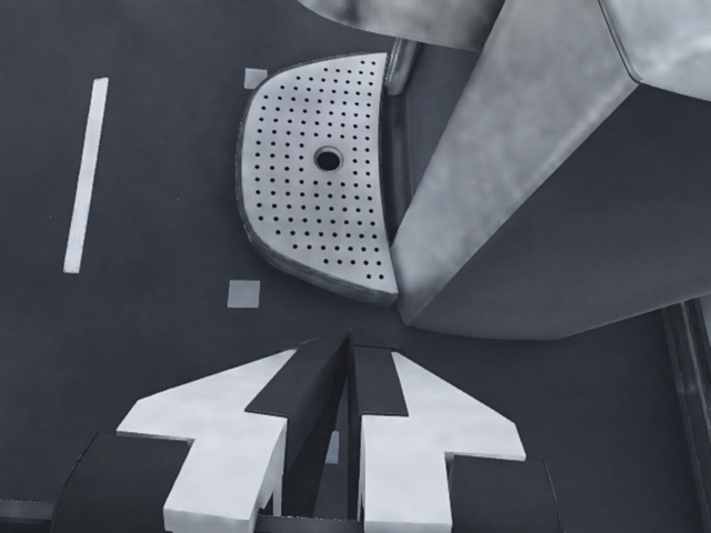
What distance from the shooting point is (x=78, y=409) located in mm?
333

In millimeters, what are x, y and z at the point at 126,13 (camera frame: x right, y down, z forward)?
(-174, -192, 428)

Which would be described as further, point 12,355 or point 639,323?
point 639,323

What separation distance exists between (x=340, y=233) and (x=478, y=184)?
0.522 ft

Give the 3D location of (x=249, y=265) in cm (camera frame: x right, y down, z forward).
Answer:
(-7.1, 0.0, 37.9)

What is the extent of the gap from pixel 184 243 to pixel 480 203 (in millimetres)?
229

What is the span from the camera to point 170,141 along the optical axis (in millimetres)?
399

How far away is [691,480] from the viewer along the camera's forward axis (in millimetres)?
380

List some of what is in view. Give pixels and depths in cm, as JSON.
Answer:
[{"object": "perforated drip tray", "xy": [361, 293], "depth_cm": 35.7}]

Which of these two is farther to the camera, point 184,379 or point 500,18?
point 184,379

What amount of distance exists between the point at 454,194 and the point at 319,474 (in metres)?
0.145

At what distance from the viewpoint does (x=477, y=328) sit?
0.358m

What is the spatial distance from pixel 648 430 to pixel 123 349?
35.2cm

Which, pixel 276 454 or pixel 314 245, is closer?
pixel 276 454

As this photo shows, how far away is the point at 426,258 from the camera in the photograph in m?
0.297

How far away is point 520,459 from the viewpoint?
83 mm

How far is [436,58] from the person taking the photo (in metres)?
0.332

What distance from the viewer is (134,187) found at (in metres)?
0.384
